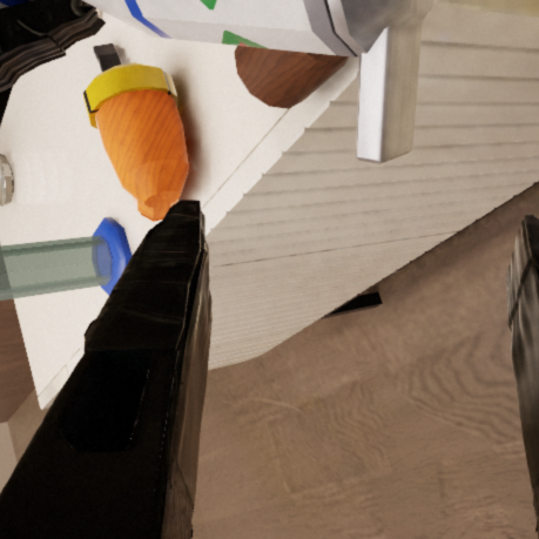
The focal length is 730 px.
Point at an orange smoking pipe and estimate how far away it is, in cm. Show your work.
Pixel: (154, 133)
Endpoints: (111, 166), (185, 142)
Size in pixels = √((185 - 111)² + (166 - 142)²) = 78 px
True size ≈ 4.7 cm
Depth = focal length × true size / size in pixels = 730 × 4.7 / 78 = 44.0 cm
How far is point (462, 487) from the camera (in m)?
0.929
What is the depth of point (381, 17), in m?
0.113
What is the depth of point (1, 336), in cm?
186.8
